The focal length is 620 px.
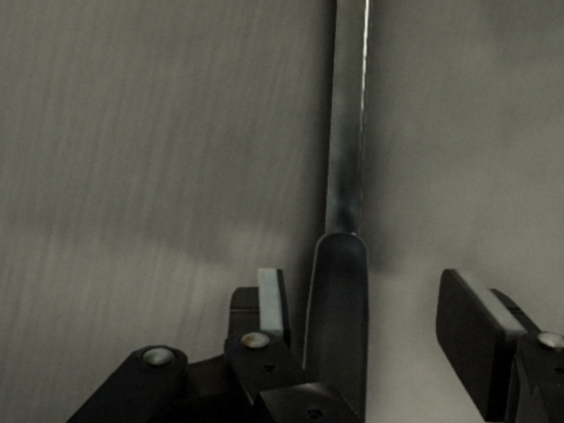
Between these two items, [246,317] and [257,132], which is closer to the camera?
[246,317]

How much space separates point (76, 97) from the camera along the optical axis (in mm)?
195

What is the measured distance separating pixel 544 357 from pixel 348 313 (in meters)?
0.07

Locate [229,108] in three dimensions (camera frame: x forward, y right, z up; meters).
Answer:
(0.194, -0.016, 0.032)

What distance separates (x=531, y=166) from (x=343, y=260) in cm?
6.5

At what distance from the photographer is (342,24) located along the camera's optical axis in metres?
0.18

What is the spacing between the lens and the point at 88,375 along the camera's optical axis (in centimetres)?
19.9

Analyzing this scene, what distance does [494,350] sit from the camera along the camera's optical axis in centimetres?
13.2

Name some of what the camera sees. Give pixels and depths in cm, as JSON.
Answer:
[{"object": "scoop", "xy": [348, 293], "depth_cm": 18.1}]

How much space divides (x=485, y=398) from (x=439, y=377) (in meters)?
0.06

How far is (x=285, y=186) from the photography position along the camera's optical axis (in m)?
0.20

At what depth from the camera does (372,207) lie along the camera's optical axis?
0.639 feet

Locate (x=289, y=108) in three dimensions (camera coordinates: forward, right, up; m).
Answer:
(0.194, 0.002, 0.032)

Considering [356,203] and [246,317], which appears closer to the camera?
[246,317]

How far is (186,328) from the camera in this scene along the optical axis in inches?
7.79

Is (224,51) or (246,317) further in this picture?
(224,51)

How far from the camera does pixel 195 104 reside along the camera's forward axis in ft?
0.64
